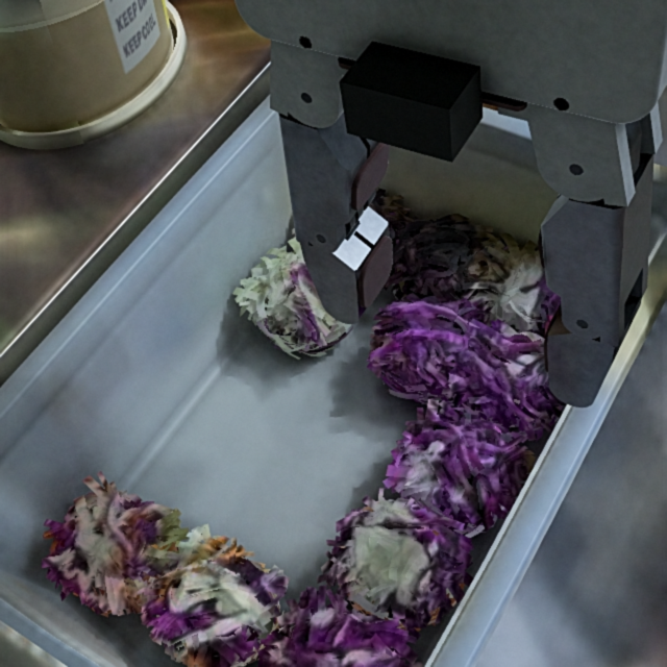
Which one is deeper in the image, pixel (126, 212) or pixel (463, 107)?
Answer: Pixel (126, 212).
Hey, which is nearer the camera, pixel (385, 512) or pixel (411, 193)?
Answer: Pixel (385, 512).
Looking at this photo, what's the depth of pixel (101, 297) in cm? No need to be exact.
Answer: Around 58 cm.
At what distance from the camera does pixel (245, 437) appear in cm? No need to be exact.
Answer: Around 64 cm.
What's the range from the camera to pixel (133, 221) in cm? No need to be exact.
Answer: Around 61 cm.
Tell me how far it is between pixel (385, 512) and pixel (245, 437). (Unit: cm) No need to be exact.
Answer: Around 13 cm.
